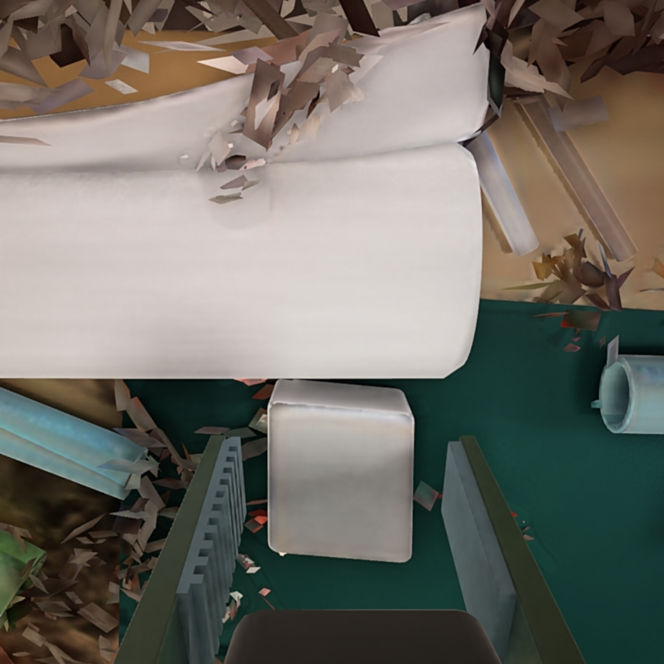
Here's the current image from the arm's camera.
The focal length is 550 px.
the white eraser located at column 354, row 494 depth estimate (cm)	14.4
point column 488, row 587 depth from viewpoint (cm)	10.1
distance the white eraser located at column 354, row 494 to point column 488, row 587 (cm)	4.9
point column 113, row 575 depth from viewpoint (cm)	17.7
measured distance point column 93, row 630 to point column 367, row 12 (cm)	19.6
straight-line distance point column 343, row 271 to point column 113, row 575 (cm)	13.2
